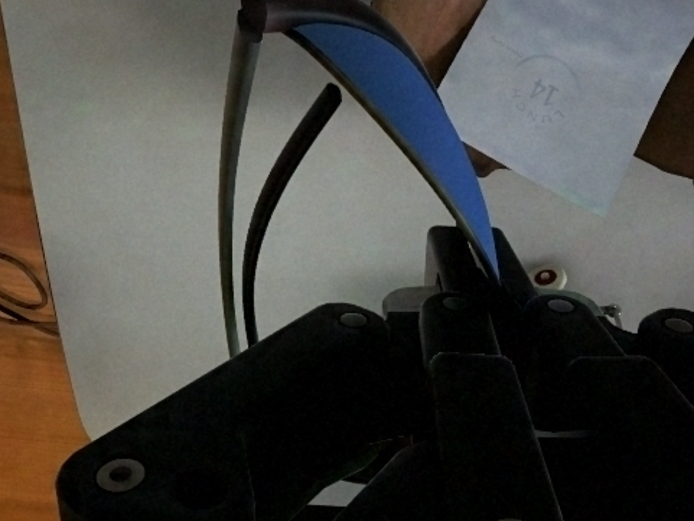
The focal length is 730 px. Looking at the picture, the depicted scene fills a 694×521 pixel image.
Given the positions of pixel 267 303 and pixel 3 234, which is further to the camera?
pixel 3 234

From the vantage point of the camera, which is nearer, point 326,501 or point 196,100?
point 196,100

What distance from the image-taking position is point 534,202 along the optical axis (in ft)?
1.239

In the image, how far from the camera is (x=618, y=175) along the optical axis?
0.904 ft

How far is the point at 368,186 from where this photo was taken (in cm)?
37.0

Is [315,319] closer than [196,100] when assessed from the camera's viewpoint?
Yes

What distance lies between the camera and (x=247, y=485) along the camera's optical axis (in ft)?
0.279

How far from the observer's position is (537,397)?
12.9 centimetres

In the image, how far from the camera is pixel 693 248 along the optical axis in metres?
0.399

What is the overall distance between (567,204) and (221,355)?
0.223 meters

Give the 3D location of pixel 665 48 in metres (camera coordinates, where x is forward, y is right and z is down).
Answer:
(0.286, 0.125, -0.083)

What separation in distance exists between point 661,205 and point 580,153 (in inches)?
5.04

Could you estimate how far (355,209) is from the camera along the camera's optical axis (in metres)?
0.379

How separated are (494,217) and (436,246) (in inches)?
9.30

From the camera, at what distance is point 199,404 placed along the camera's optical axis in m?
0.098

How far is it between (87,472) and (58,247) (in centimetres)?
33.5

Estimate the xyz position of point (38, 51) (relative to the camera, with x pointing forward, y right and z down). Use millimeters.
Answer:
(322, -137, -93)
